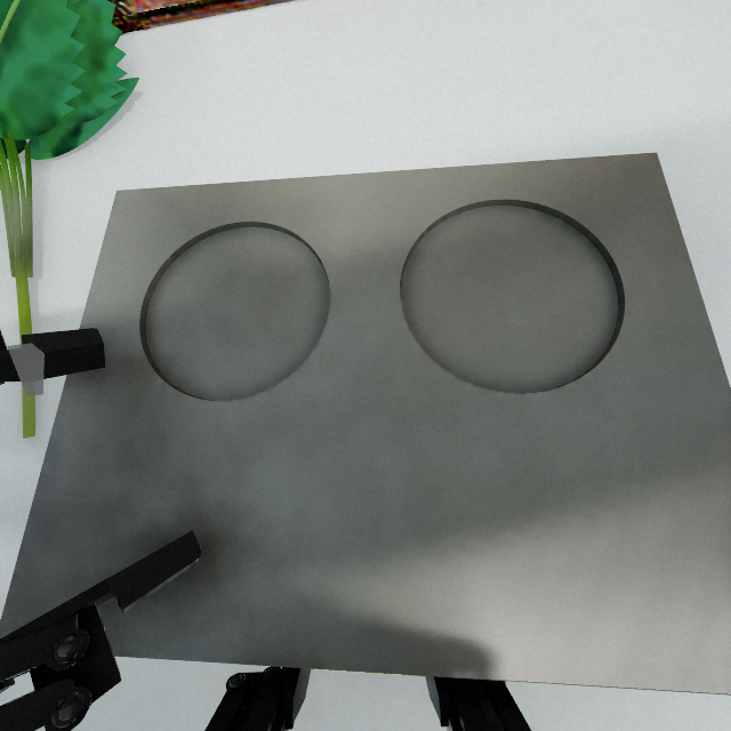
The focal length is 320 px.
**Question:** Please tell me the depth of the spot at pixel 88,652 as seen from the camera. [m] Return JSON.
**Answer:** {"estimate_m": 0.071}

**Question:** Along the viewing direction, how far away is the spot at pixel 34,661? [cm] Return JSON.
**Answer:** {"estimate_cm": 6.5}

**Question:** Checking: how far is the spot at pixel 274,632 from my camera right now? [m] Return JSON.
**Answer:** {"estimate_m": 0.098}

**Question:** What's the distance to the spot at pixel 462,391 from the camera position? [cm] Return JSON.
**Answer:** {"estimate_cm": 11.3}

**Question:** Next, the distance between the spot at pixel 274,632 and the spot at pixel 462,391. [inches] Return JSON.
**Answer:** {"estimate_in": 3.8}

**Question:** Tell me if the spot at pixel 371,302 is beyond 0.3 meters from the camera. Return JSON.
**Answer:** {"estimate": false}

